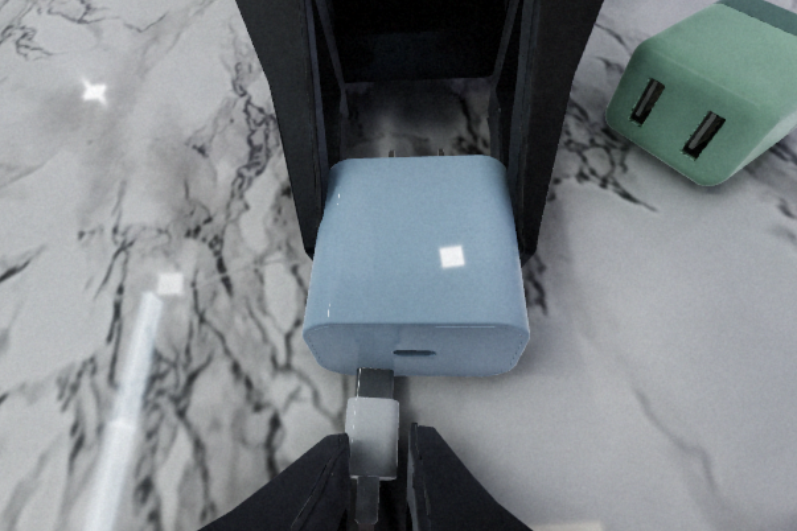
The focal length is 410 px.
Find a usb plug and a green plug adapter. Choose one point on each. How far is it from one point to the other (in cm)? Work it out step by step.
Usb plug: pixel (368, 411), depth ≈ 8.4 cm
Green plug adapter: pixel (668, 106), depth ≈ 11.4 cm
Difference across the image ≈ 11.2 cm
Depth difference = 11.4 - 8.4 = 3.0 cm
Distance = √(difference across the image² + depth difference²) = √(11.2² + 3.0²) = 11.6 cm
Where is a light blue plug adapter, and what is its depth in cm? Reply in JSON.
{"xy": [387, 296], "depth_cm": 7.4}
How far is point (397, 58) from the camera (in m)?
0.130
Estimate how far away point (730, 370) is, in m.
0.094
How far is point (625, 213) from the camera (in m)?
0.117
